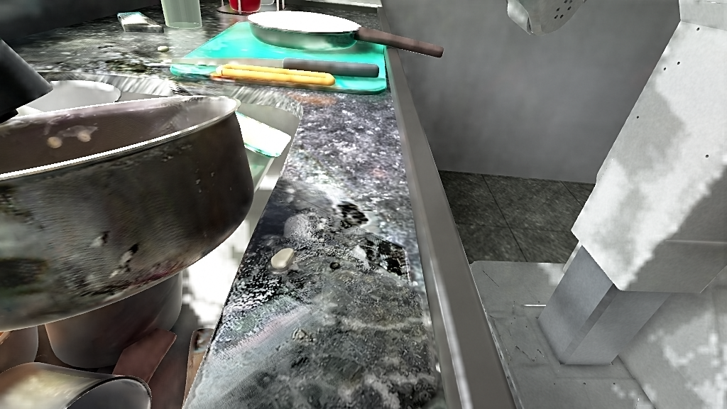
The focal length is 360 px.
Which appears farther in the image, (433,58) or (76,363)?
(433,58)

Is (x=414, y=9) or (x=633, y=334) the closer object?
(x=633, y=334)

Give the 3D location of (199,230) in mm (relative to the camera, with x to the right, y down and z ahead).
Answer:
(-82, 13, 178)

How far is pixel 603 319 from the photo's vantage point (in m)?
0.682

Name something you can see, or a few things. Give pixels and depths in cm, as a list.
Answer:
- reddish-brown spatula [135,358]: 25.1 cm
- small flat box [145,23]: 59.3 cm

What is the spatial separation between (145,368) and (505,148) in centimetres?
190.7

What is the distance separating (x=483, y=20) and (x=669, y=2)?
76.4cm

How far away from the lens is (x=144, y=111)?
0.932 ft

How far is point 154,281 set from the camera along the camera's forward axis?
0.554 feet

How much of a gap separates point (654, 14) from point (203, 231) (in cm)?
204.6

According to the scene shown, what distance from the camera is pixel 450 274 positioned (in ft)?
0.582

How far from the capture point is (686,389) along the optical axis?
2.121 feet

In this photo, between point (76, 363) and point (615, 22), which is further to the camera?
point (615, 22)

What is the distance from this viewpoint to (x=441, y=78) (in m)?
1.675

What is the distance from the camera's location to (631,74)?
1.659 metres

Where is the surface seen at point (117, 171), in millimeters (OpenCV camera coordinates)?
(-98, -13, 143)

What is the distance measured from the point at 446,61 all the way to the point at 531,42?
37.2 centimetres

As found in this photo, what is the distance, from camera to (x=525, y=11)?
617mm
